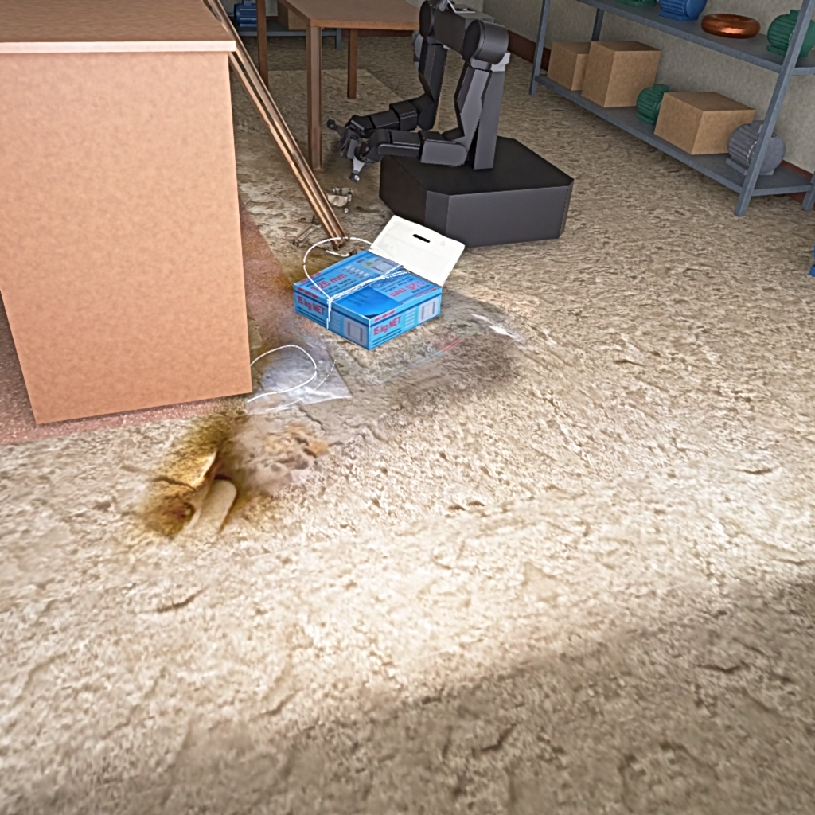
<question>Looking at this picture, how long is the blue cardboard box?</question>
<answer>My estimate is 52 cm.</answer>
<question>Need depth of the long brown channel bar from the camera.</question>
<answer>Depth: 262 cm.</answer>
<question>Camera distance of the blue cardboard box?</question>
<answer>The depth is 236 cm.</answer>
